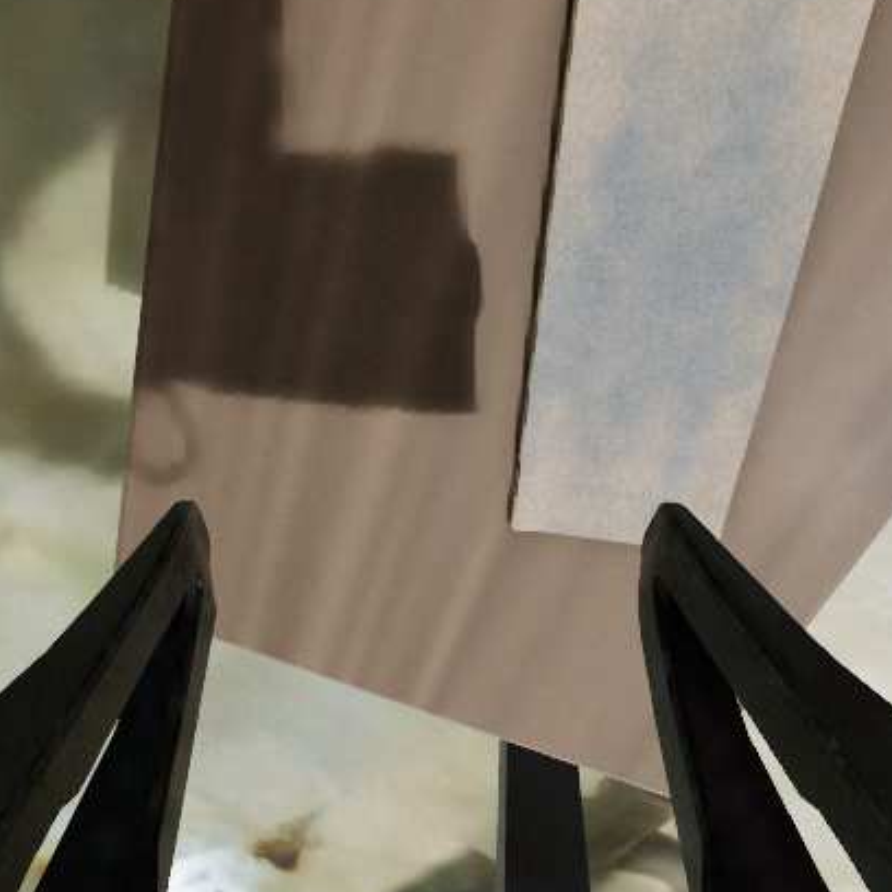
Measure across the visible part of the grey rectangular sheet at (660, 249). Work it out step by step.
Real size: about 6.4 cm
Edge pixels: (544, 235), (799, 266)
Size in pixels = sqrt((799 - 544)^2 + (266 - 235)^2) = 257 px
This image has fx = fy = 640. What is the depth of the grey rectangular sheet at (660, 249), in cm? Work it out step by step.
Distance from the camera = focal length * real size / size in pixels = 640 * 6.4 / 257 = 15.9 cm
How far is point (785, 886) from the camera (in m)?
0.091
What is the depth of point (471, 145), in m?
0.167
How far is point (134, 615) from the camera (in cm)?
8.5
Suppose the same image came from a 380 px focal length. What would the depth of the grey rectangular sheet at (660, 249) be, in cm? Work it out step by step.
Distance from the camera = focal length * real size / size in pixels = 380 * 6.4 / 257 = 9.5 cm
